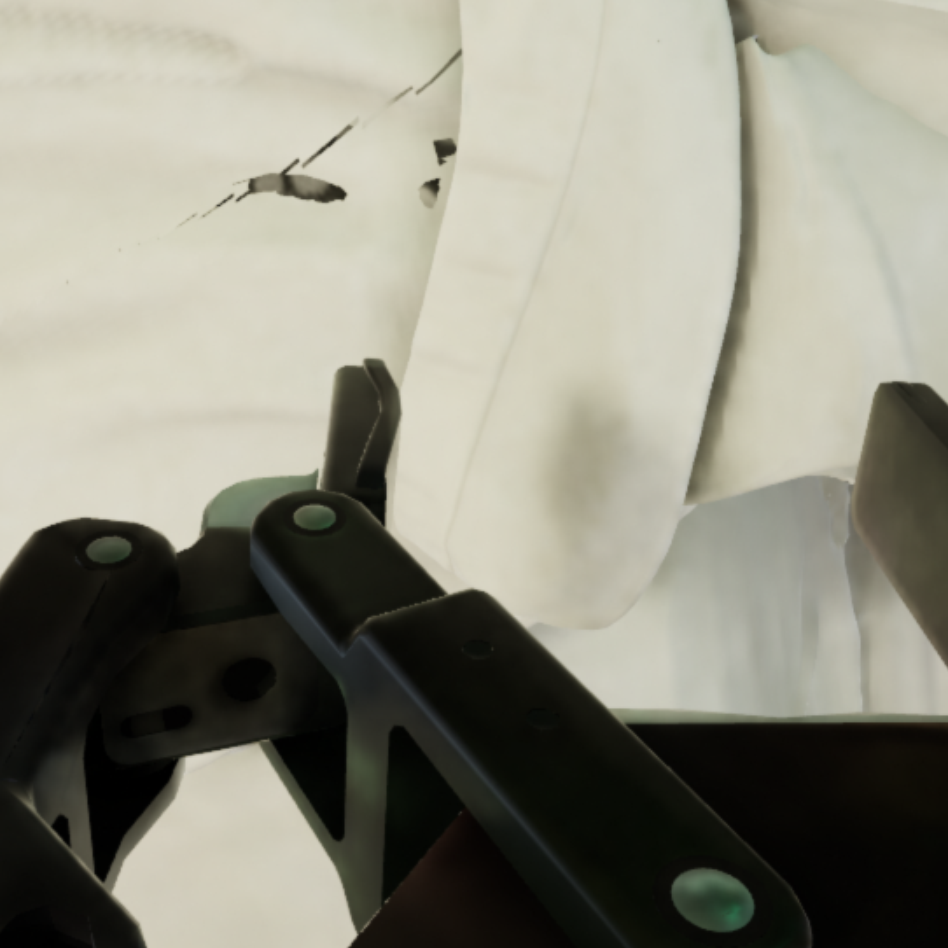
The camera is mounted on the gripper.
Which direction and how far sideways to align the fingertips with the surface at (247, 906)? Left 0.074 metres
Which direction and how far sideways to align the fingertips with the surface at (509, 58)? Left 0.011 metres
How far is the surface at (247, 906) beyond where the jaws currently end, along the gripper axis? 0.105 metres
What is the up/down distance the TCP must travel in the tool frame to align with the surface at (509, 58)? Up 0.038 metres
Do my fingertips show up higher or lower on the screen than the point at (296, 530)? Higher
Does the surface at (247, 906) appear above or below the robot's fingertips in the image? Below
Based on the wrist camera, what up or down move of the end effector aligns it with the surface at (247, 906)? Down 0.199 metres
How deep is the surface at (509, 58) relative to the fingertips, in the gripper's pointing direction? 0.056 metres
